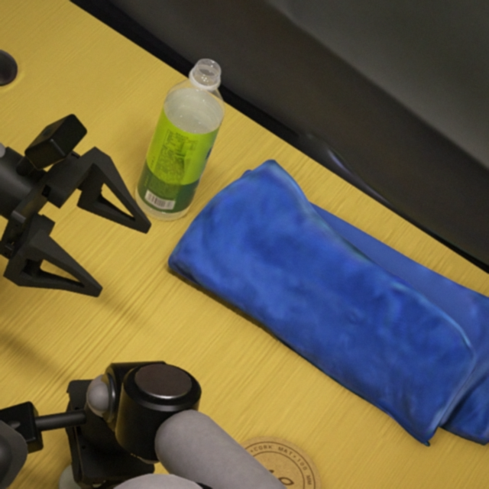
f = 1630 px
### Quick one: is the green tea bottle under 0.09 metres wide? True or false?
True.

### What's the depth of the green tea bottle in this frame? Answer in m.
1.68 metres.

